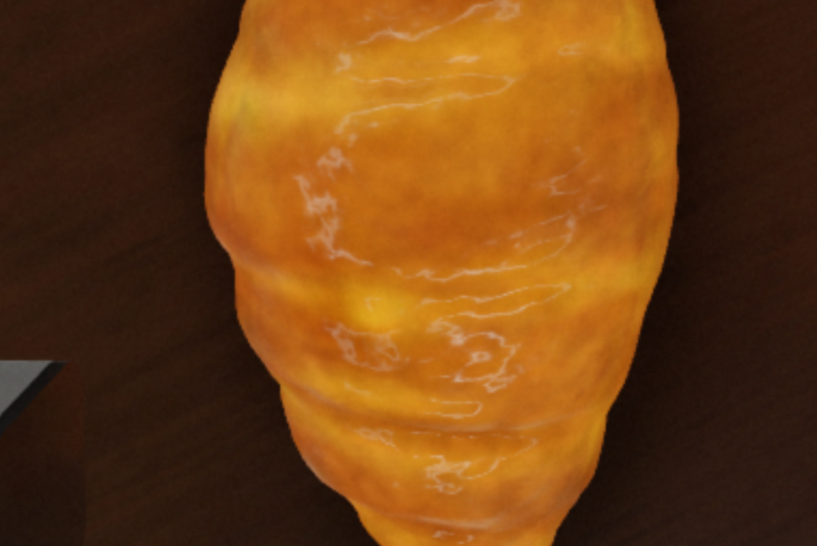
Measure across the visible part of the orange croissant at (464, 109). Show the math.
Physical size: about 6.7 cm
Endpoints: (237, 36), (676, 179)
Apparent size = sqrt((676 - 237)^2 + (179 - 36)^2) = 462 px
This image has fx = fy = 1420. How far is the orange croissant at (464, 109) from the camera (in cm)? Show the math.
Distance from the camera = focal length * physical size / apparent size = 1420 * 6.7 / 462 = 20.6 cm
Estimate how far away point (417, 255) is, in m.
0.192
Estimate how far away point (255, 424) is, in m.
0.244
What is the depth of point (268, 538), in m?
0.248
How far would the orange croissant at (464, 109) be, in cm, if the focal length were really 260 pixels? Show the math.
Distance from the camera = focal length * physical size / apparent size = 260 * 6.7 / 462 = 3.8 cm
